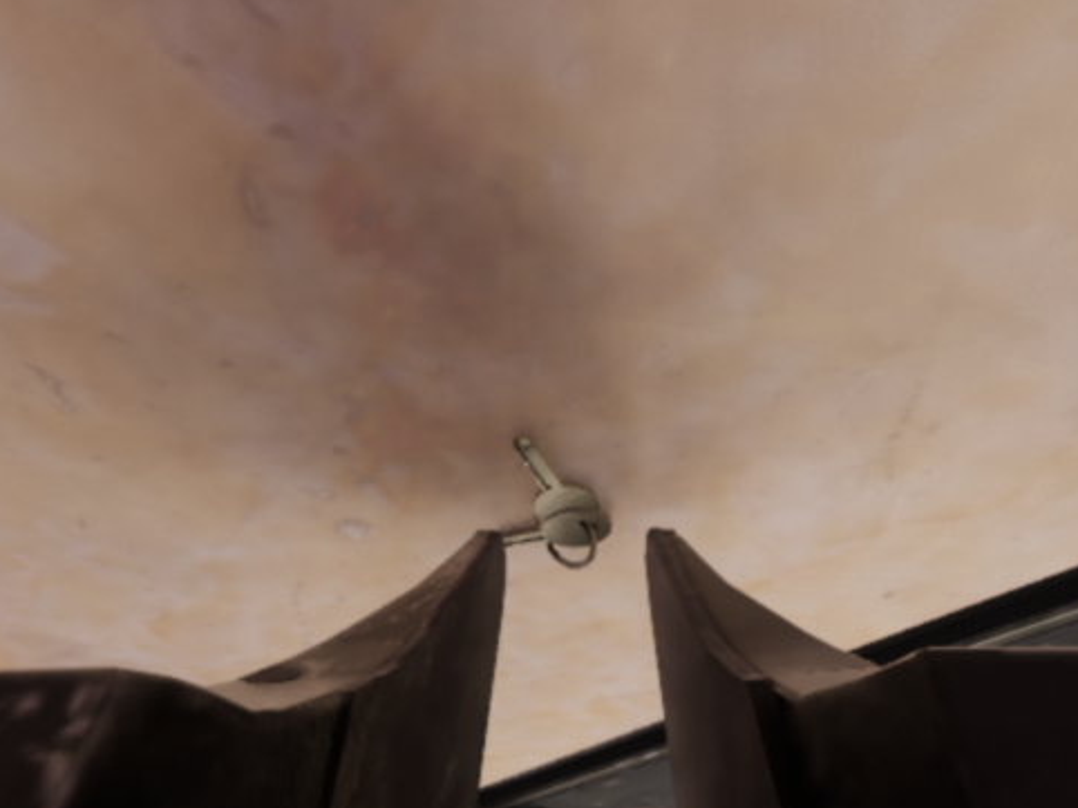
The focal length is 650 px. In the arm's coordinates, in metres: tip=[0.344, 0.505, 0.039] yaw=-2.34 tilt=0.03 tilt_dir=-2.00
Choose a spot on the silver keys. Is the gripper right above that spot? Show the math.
Silver keys: at (560, 504)
Spot straight below the gripper: (576, 491)
Error right in the image: about -0.004 m
Error up in the image: about -0.005 m
Image right, in the arm's axes = (cos(yaw), sin(yaw)) = (cos(-2.34), sin(-2.34)) = (-0.696, -0.718)
Image up, in the arm's axes = (-sin(yaw), cos(yaw)) = (0.718, -0.696)
Move = error right * image right + error up * image up = -0.004 * (-0.696, -0.718) + (-0.005) * (0.718, -0.696) = (-0.001, 0.006) m
New position = tip + move = (0.344, 0.505) + (-0.001, 0.006) = (0.343, 0.511) m
Length of the move = sqrt((-0.001)^2 + 0.006^2) = 0.006 m
Lined up (within 0.02 m)? 0.006 < 0.02, so yes
